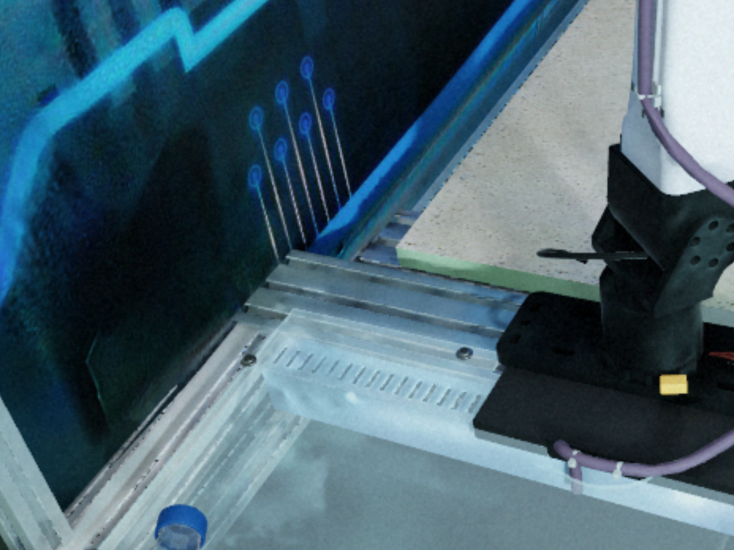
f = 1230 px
Between point (100, 485) and point (8, 43), the one closer to the camera is point (8, 43).
From the viewpoint of this photo, point (655, 171) is 69.4 cm away.
Point (655, 171) and point (287, 120) sit about 34.4 cm from each other.
The camera is separated from point (530, 258) by 92.6 cm.
The estimated depth of point (318, 71) from the camera is 97.5 cm.
